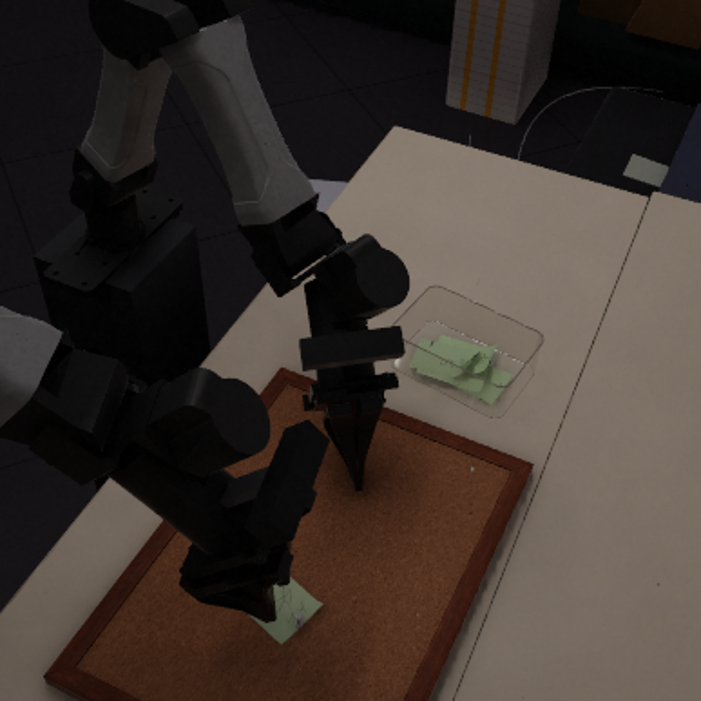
The camera's distance to the spot at (x=169, y=209) comes out to 4 feet.
The camera's distance to the clear box located at (x=488, y=326) comes out to 4 feet.
The camera's distance to the spot at (x=205, y=249) comes out to 8 feet.
The camera's distance to the spot at (x=437, y=281) comes out to 4 feet.
The camera's distance to the spot at (x=287, y=547) comes out to 3 feet.
The camera's distance to the spot at (x=694, y=283) comes out to 4 feet.
Of the spot at (x=46, y=486) and the spot at (x=104, y=220), the lower depth value goes to the spot at (x=104, y=220).
The segment joining the spot at (x=46, y=486) and the clear box located at (x=488, y=326) has a length of 4 feet.
